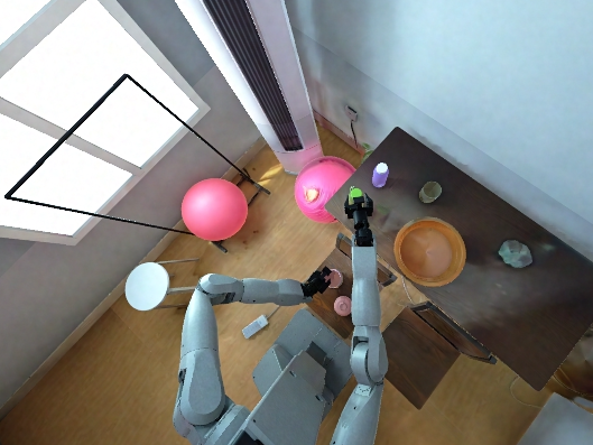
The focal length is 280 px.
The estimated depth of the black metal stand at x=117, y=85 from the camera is 1.06 meters.
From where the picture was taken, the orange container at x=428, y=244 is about 1.24 meters away.
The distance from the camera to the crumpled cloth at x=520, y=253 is 1.17 meters.
